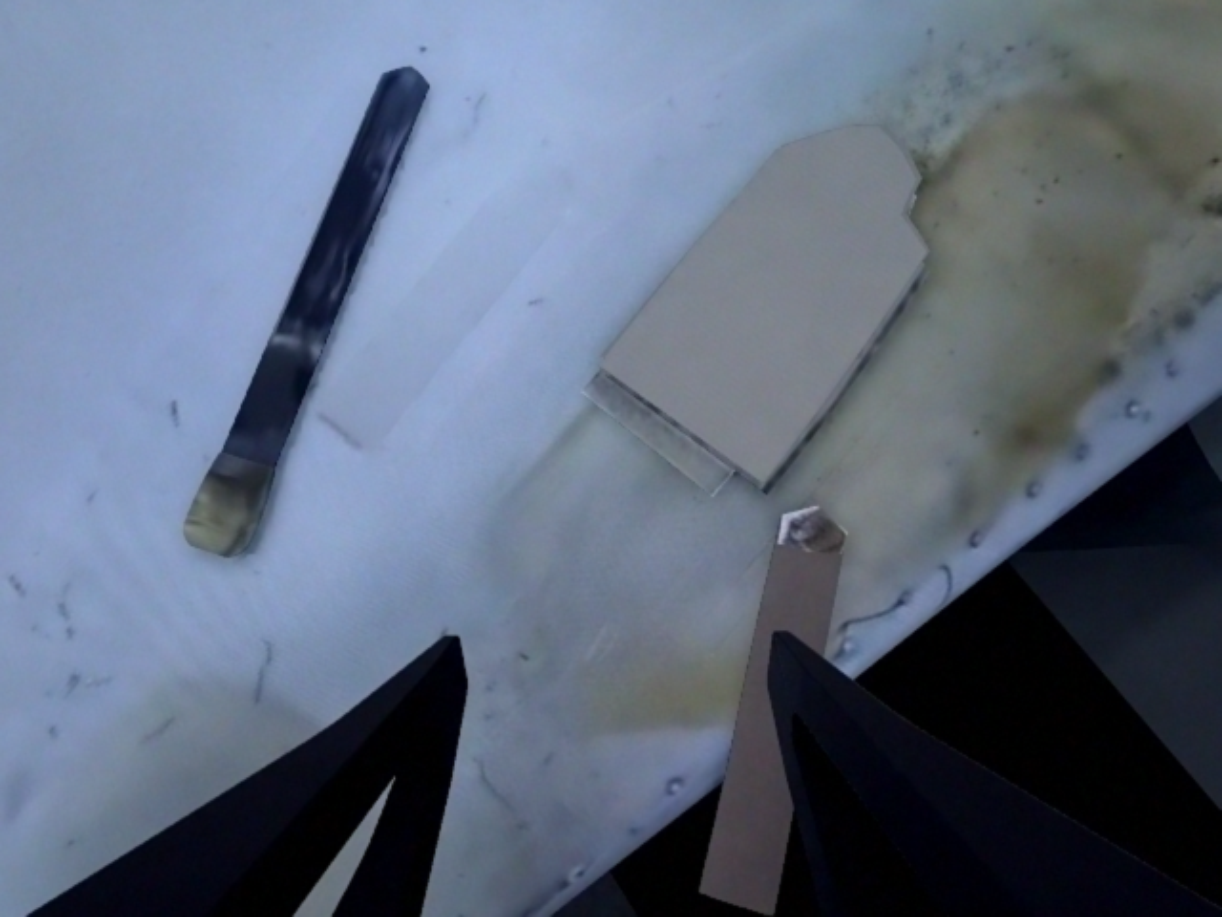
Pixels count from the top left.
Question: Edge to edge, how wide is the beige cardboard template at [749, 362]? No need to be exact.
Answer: 8 cm

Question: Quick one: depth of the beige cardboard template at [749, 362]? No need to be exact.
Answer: 21 cm

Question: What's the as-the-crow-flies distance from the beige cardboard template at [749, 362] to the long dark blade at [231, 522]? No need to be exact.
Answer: 21 cm

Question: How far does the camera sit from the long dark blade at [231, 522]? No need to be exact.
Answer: 20 cm

